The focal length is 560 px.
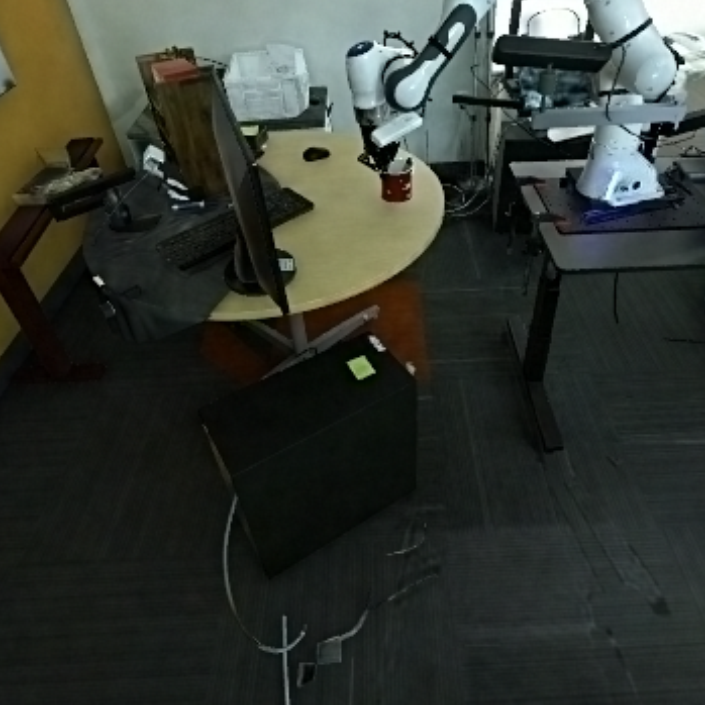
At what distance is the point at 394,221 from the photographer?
1.53 metres

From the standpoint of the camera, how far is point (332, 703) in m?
1.38

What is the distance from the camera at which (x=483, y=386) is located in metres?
2.02

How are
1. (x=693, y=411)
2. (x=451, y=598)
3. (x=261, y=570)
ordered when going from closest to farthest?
1. (x=451, y=598)
2. (x=261, y=570)
3. (x=693, y=411)

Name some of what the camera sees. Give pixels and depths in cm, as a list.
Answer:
- black monitor [265, 275]: 113.8 cm
- white bin [279, 81]: 245.1 cm
- large black box [332, 439]: 136.8 cm

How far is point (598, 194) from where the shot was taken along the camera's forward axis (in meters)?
1.39

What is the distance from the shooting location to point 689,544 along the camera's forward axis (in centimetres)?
154.8

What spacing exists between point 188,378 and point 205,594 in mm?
839

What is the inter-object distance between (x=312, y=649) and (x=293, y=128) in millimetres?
2091

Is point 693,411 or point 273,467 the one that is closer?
point 273,467

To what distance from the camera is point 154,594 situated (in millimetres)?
1610

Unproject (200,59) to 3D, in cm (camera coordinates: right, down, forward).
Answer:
(-77.1, -152.4, 278.9)

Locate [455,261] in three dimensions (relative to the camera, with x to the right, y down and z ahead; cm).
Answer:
(50.2, -44.9, 259.5)

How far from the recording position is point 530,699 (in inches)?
52.82

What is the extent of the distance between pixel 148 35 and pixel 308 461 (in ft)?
8.09

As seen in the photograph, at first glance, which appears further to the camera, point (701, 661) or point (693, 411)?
point (693, 411)

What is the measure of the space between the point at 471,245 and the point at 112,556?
1956 mm

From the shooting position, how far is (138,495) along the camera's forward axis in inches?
72.28
